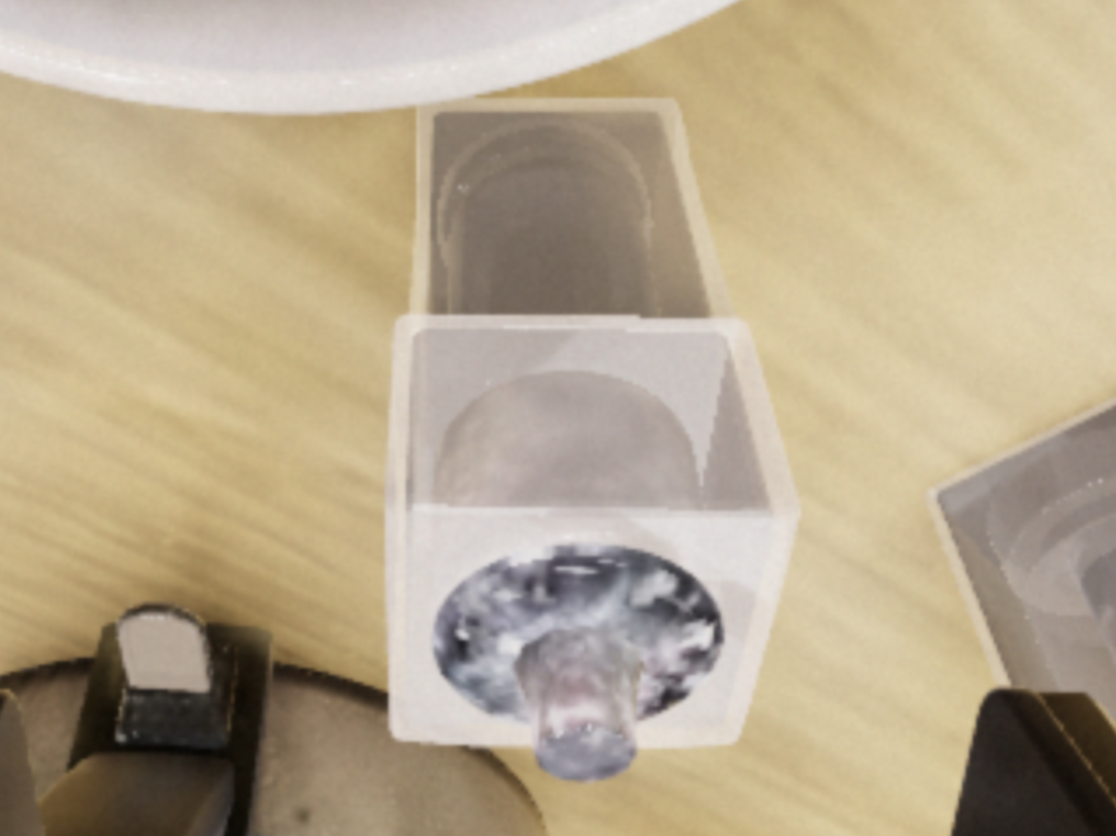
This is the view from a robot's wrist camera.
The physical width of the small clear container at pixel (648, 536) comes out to 1.5 in.
